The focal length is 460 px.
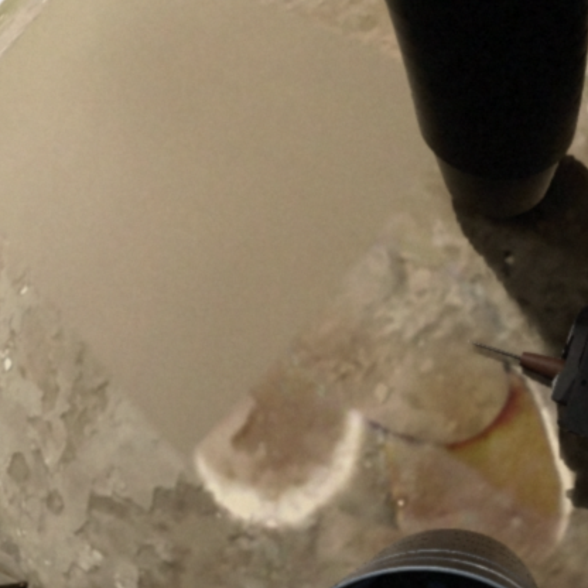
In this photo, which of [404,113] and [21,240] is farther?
[21,240]

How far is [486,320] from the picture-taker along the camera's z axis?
1.273 feet

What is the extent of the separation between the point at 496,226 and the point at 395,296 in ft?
0.394

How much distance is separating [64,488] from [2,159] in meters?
0.698

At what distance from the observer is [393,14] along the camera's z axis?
24.6cm

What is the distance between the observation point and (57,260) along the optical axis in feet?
2.048

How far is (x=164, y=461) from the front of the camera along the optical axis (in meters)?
0.463

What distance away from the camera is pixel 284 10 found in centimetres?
60.9

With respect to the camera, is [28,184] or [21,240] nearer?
[21,240]

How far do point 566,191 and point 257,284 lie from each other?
0.332 meters

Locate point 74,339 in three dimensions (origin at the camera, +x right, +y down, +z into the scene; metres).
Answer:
(-0.293, 0.063, 0.563)

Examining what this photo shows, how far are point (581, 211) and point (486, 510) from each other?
0.288m

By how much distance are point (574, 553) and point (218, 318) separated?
42.2 centimetres

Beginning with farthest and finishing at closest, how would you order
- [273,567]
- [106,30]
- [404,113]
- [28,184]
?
1. [106,30]
2. [28,184]
3. [404,113]
4. [273,567]

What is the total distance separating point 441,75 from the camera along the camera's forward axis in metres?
0.255

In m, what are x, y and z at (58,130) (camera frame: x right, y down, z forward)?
(-0.438, -0.303, 0.740)

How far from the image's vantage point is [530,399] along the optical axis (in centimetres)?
35.4

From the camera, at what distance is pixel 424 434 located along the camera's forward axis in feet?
1.245

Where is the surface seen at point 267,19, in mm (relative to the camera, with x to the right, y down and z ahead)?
(-36, -421, 616)

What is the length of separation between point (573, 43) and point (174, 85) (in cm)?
58.7

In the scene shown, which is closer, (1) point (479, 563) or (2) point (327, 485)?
(1) point (479, 563)

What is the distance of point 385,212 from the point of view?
455mm

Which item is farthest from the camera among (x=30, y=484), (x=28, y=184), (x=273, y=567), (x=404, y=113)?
(x=28, y=184)
